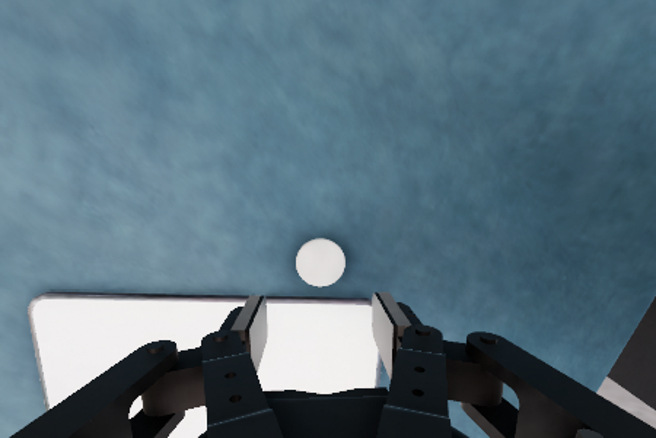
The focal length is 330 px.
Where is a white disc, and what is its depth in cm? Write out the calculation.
Pixel: (325, 267)
Edge pixels: (296, 262), (345, 262)
Span in pixels = 345 - 296 = 49 px
Real span: about 2.9 cm
Distance from the camera = focal length * real span / span in pixels = 330 * 2.9 / 49 = 19.5 cm
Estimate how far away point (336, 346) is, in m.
0.213
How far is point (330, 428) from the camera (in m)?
0.070
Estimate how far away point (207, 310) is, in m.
0.205
